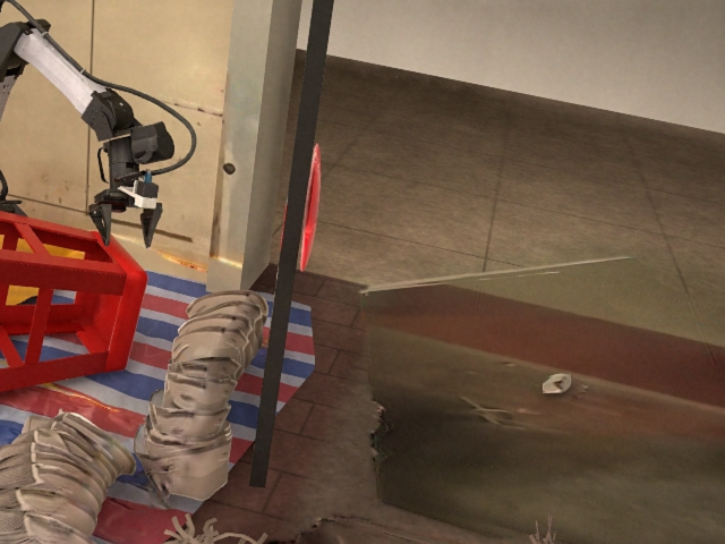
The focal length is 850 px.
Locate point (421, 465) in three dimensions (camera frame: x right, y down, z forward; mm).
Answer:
(107, 347, 1533)

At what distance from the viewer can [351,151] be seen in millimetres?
3327

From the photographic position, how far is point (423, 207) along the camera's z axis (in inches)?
111.84

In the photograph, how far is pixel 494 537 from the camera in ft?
4.544

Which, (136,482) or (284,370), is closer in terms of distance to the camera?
(136,482)

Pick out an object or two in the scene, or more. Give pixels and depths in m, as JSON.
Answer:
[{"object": "crumpled tissue", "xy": [551, 384], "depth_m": 1.837}, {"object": "red plastic stool", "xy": [110, 303], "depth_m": 1.708}]

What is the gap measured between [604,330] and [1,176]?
1.490 metres

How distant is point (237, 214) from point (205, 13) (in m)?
0.437

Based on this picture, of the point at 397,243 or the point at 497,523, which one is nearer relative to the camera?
the point at 497,523

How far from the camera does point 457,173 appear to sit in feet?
10.743

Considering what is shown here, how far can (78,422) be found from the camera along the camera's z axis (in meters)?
1.241

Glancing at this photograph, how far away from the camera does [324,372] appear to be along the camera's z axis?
177.3 cm

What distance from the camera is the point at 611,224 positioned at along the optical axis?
118.15 inches

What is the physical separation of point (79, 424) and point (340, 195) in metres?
1.687

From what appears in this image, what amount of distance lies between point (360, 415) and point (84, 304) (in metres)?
0.619

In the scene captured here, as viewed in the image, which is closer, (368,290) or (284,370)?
(284,370)

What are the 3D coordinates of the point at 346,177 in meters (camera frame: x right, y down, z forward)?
(-0.058, -0.334, 3.010)

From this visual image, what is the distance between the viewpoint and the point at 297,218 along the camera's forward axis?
119.1 centimetres
